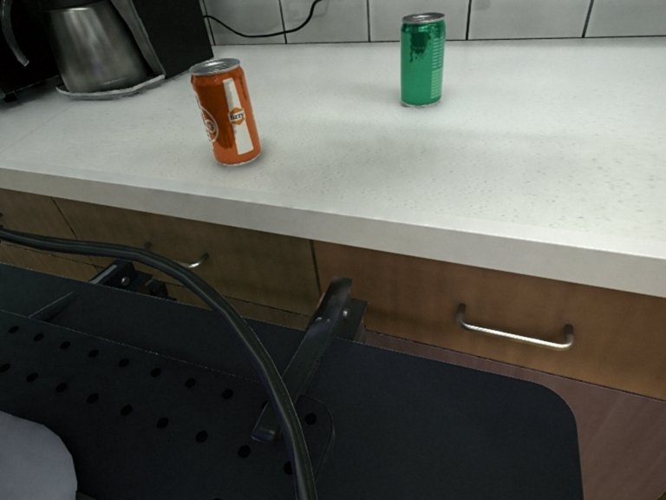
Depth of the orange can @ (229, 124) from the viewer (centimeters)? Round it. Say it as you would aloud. Forty-four centimetres.
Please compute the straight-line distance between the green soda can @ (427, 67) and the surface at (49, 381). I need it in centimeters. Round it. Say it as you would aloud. Fifty-one centimetres.
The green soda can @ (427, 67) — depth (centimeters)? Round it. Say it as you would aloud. Fifty-two centimetres.
